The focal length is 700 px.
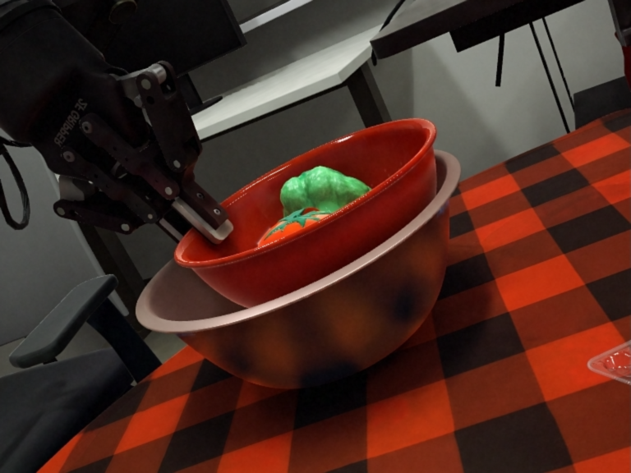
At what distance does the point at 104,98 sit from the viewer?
402 mm

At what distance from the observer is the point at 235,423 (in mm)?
388

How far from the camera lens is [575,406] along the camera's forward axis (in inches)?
11.11

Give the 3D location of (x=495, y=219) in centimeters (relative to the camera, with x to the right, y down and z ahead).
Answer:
(12.5, -1.2, 48.2)

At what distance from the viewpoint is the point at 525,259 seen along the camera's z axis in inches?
16.23

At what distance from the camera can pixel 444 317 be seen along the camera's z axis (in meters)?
0.392

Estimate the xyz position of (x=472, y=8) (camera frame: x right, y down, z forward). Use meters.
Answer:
(0.134, -0.196, 0.598)

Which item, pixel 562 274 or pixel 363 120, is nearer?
pixel 562 274

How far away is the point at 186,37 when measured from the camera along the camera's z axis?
228.3 cm

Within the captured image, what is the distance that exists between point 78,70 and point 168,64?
5.1 centimetres

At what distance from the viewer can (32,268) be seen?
1456mm

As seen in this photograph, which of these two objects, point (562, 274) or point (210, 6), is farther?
point (210, 6)

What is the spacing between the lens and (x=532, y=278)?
1.273 feet

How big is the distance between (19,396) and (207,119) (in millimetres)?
944

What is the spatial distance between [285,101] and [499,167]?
1.232m

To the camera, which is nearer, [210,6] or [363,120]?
[363,120]

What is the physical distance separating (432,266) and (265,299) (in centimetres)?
8.7

